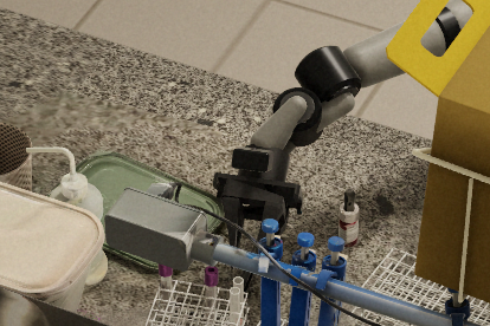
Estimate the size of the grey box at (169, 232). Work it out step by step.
Actual size ≈ 12.0 cm
Edge pixels: (107, 212), (215, 248)
Size in the image = √((215 − 107)² + (248 − 212)²) = 114 px
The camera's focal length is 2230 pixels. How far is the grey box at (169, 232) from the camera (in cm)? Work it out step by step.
Depth = focal length × actual size ÷ size in the image = 2230 × 12.0 ÷ 114 = 234.7 cm
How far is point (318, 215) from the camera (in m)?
2.761
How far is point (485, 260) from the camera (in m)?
2.121
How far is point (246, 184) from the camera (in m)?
2.587
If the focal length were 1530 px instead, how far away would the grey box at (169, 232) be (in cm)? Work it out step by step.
Depth = focal length × actual size ÷ size in the image = 1530 × 12.0 ÷ 114 = 161.1 cm
